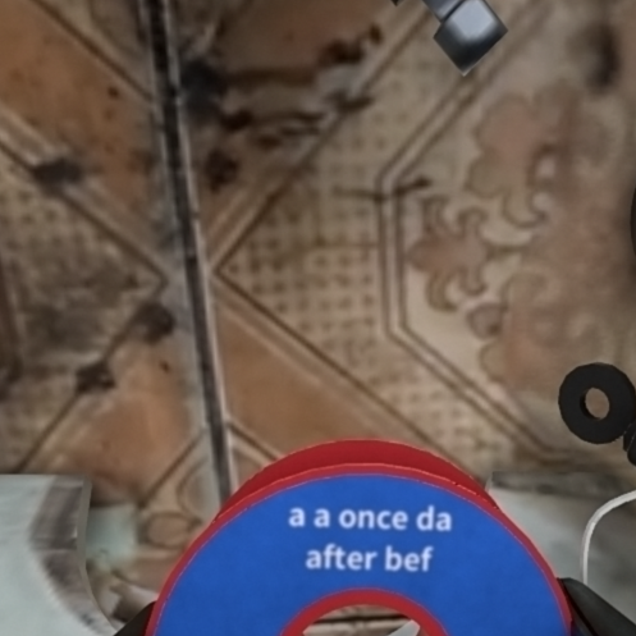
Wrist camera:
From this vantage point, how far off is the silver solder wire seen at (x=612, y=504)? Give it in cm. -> 9.9 cm.
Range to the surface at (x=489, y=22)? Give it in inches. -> 7.3 in.
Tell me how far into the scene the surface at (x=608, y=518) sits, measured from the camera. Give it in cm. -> 23.4 cm.
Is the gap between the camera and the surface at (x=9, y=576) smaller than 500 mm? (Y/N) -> Y.
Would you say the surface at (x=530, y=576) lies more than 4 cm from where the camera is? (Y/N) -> Y.
